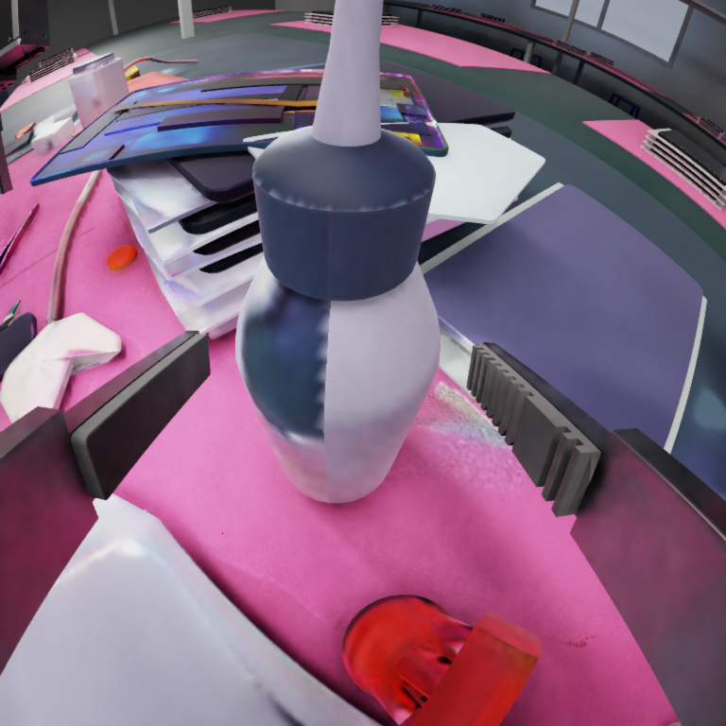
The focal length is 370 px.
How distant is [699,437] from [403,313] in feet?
0.819

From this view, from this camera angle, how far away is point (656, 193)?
376 millimetres

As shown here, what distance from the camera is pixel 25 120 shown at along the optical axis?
47.9 centimetres

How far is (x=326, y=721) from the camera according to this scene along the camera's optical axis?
0.079m

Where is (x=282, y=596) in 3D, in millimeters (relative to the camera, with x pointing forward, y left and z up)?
(125, 32, -92)

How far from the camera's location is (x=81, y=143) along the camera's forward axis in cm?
16.4

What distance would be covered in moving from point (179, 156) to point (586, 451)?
205mm

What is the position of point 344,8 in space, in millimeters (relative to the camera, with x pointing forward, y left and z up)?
(29, 2, 41)

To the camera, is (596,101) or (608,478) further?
(596,101)

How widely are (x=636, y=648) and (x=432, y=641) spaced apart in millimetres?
118

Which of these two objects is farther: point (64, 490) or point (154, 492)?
point (154, 492)

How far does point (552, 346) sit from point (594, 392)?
3.4 cm

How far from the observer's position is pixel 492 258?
21.8 cm

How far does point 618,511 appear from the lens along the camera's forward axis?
3.9cm

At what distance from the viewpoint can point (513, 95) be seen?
0.518 m

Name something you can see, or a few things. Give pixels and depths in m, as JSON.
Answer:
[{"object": "white crumpled cloth", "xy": [37, 381], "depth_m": 0.147}, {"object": "white power adapter", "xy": [60, 133], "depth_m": 0.338}, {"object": "orange round cap", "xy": [113, 264], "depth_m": 0.207}, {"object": "tablet", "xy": [166, 118], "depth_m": 0.169}]

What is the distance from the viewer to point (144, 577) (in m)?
0.098
